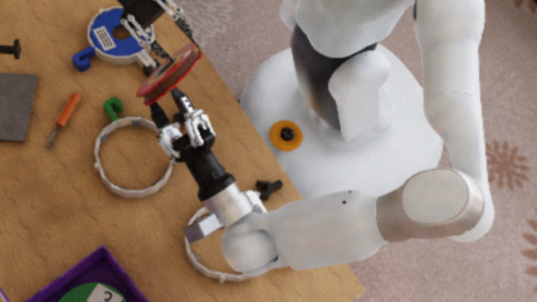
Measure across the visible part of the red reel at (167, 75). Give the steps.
Real size ≈ 11.2 cm
Opposite edges: (144, 99), (194, 49)
Size in pixels = √((194 − 144)² + (99 − 49)²) = 71 px
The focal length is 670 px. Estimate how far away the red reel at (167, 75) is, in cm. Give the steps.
Distance from the camera = focal length × real size ÷ size in pixels = 670 × 11.2 ÷ 71 = 105.7 cm
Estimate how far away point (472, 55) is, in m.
1.043
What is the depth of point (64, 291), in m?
1.147
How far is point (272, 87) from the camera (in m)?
1.944
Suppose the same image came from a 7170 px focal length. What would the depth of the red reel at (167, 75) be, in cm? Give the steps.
Distance from the camera = focal length × real size ÷ size in pixels = 7170 × 11.2 ÷ 71 = 1131.0 cm
